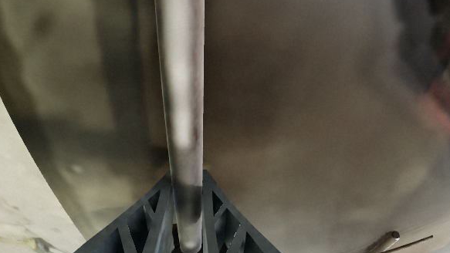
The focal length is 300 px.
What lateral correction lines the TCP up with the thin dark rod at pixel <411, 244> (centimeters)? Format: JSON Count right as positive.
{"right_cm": 12.5}
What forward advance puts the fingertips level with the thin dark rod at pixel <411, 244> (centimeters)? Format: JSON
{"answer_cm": 1.9}
